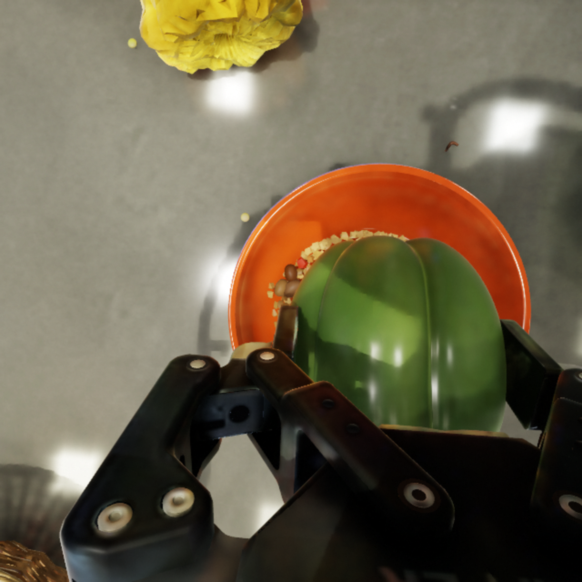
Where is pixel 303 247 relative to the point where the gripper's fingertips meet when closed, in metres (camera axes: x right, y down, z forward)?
(-0.033, -0.037, 0.060)

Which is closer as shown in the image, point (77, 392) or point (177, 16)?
point (177, 16)

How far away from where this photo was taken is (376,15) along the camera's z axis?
0.227 meters

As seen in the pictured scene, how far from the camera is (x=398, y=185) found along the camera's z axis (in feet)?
0.665

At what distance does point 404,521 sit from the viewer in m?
0.067

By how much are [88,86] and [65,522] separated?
0.240m

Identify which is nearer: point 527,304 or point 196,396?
point 196,396

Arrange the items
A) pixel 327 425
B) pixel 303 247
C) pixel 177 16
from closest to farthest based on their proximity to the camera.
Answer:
pixel 327 425 → pixel 177 16 → pixel 303 247

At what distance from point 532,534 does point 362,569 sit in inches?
1.20

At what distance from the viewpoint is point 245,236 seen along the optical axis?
0.241 metres

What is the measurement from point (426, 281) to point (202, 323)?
0.144 metres

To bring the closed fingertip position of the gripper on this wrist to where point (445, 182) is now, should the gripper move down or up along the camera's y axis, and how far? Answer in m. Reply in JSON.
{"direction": "up", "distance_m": 0.061}

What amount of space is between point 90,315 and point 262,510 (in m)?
0.155

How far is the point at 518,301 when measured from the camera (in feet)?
0.628

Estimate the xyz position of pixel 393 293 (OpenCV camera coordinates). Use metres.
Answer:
(0.032, 0.001, 0.134)

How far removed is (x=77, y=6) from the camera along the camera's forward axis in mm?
234

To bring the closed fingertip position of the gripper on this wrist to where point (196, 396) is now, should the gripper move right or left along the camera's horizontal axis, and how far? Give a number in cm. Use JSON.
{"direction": "left", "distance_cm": 6.2}

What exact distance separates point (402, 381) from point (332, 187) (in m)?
0.106

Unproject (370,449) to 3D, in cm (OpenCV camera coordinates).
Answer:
(1.5, 3.0, 7.9)

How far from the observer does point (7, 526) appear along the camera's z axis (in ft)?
0.864

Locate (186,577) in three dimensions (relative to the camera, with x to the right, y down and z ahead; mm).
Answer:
(-17, 46, 68)

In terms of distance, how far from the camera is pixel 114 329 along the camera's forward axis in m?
0.249

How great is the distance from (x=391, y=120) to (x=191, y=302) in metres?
0.151

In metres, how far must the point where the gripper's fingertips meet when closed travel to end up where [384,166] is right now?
0.070

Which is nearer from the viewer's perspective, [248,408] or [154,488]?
[154,488]

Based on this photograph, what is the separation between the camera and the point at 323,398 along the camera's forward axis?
93 millimetres

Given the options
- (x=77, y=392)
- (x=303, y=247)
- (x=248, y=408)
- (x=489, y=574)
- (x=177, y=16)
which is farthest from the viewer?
(x=77, y=392)
